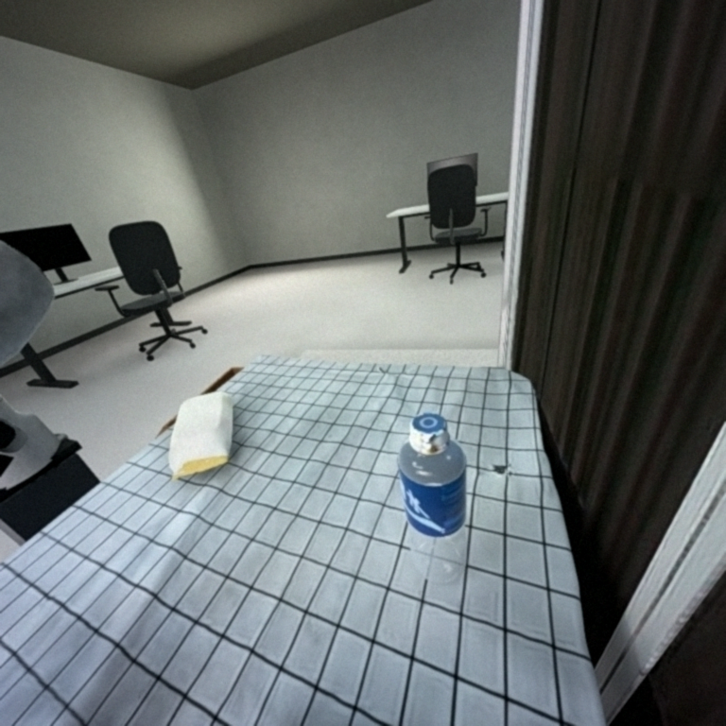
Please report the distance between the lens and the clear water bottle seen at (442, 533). Approx. 28.5 cm
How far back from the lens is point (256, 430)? Approx. 62.5 cm
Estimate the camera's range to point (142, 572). Approx. 40.3 cm
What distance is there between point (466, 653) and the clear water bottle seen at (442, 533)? Approx. 11.2 cm
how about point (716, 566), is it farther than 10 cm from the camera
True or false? True
